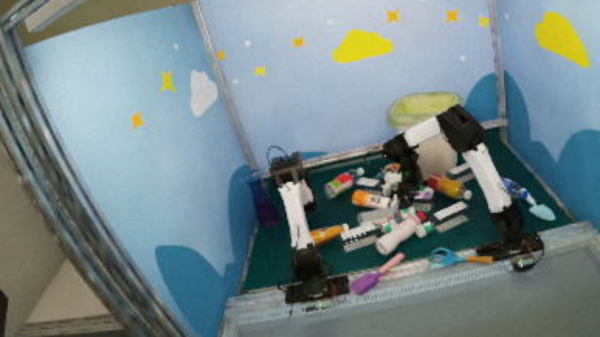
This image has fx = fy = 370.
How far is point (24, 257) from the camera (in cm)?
144.2
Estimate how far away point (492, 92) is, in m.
1.579
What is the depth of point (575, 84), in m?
0.963
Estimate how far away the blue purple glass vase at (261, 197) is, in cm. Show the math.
Actual size ~ 23.4 cm
Opposite edges: (249, 170), (274, 225)
Size in the image = sqrt((274 - 249)**2 + (225 - 170)**2) = 60 px
Depth = focal length * actual size / size in the image = 370 * 23.4 / 60 = 144.3 cm
